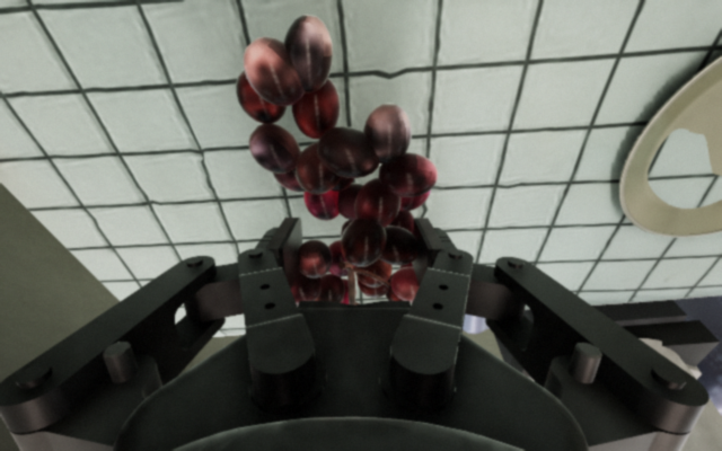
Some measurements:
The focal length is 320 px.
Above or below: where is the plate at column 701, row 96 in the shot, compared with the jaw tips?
above
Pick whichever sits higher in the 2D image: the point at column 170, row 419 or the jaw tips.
the jaw tips
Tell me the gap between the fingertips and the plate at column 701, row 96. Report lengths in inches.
8.1
